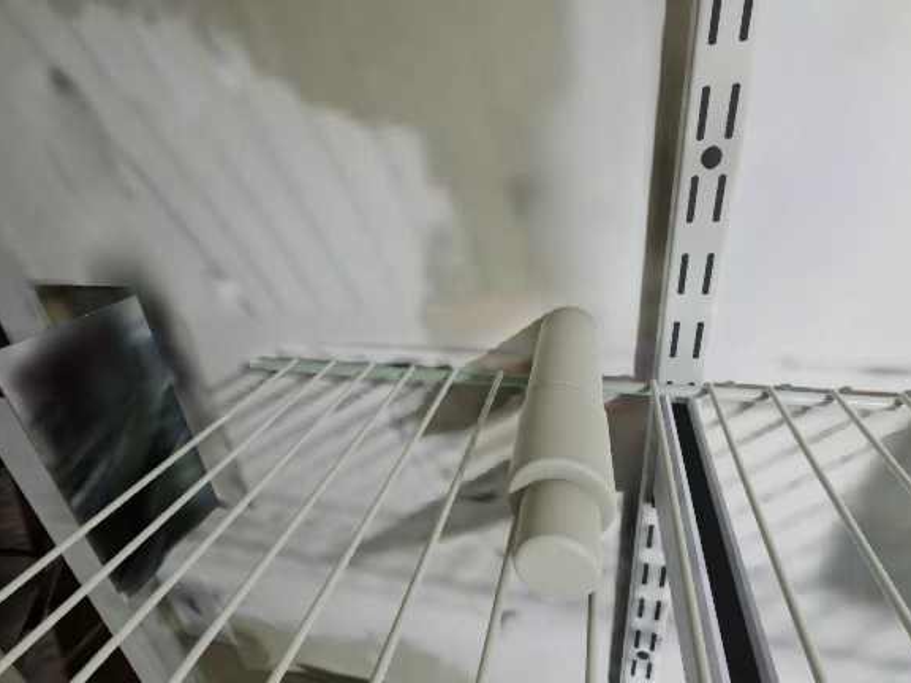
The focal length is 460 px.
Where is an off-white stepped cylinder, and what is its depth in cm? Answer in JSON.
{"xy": [559, 429], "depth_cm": 14.1}
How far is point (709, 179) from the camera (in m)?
0.184
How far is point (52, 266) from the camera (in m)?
0.321
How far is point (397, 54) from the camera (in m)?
0.210
